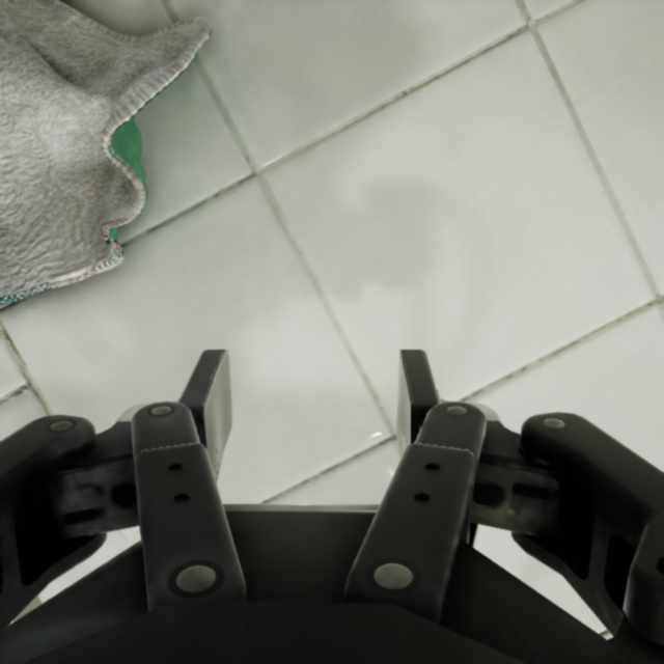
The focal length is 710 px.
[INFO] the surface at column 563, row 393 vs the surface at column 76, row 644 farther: The surface at column 563, row 393.
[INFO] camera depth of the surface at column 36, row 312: 10 in.
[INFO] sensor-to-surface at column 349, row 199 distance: 10 in.
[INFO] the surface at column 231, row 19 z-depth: 10 in.
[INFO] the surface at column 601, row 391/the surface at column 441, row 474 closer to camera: The surface at column 441, row 474.
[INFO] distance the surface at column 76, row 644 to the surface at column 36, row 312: 9 in.
